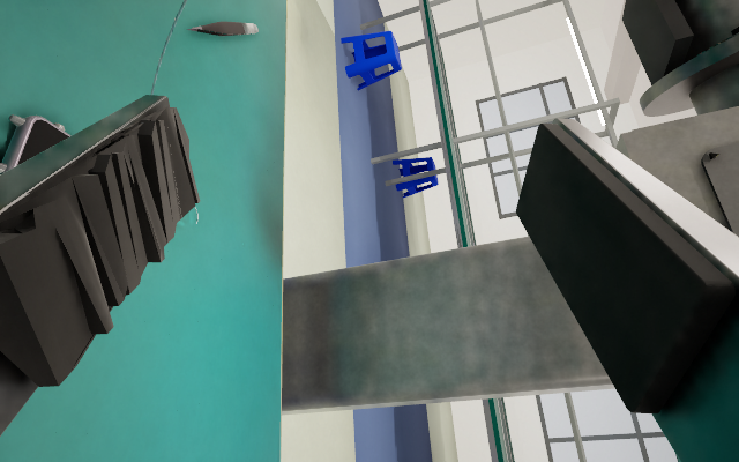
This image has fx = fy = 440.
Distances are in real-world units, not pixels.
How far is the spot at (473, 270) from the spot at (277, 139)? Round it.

10 inches

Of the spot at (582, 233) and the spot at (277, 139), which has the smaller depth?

The spot at (582, 233)

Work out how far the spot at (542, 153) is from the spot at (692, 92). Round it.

23 inches

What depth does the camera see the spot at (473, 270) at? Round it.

18 inches

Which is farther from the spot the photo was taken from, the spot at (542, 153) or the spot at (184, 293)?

The spot at (184, 293)

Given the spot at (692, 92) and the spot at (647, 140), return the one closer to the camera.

The spot at (647, 140)

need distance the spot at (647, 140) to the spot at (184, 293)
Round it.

17 inches

